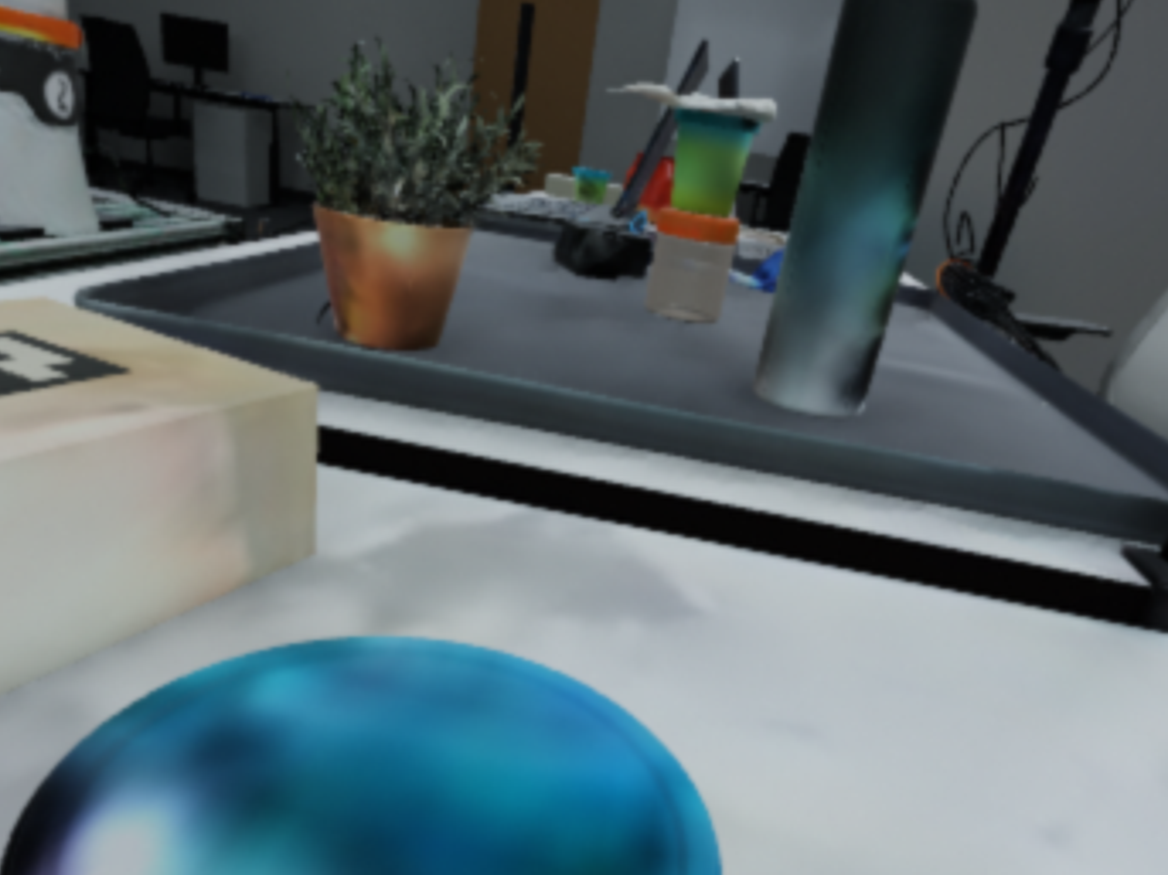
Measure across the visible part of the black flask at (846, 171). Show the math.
Actual size ≈ 7.0 cm
Endpoints: (803, 161), (925, 192)
Size in the image = √((925 − 803)² + (192 − 161)²) = 126 px
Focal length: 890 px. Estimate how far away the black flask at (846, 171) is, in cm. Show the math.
Depth = focal length × actual size ÷ size in the image = 890 × 7.0 ÷ 126 = 49.4 cm
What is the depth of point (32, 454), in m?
0.207
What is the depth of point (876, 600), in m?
0.347
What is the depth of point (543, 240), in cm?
115.8
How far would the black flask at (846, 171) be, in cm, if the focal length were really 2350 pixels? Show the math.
Depth = focal length × actual size ÷ size in the image = 2350 × 7.0 ÷ 126 = 130.6 cm
